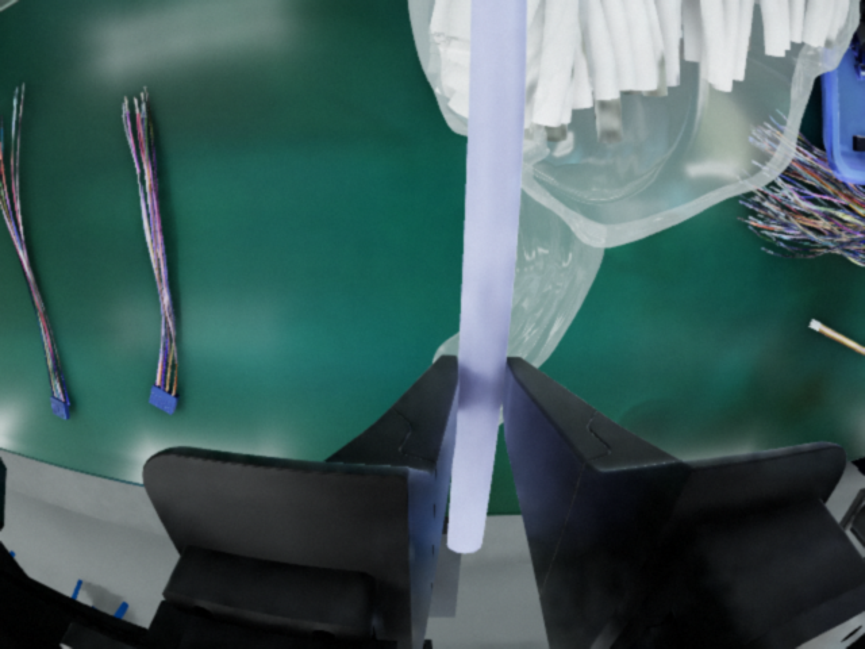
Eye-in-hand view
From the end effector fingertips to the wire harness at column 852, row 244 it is 323 mm.
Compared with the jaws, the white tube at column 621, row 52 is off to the right.
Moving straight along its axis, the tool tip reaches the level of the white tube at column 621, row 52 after 89 mm.
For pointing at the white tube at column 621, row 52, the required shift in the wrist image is up.
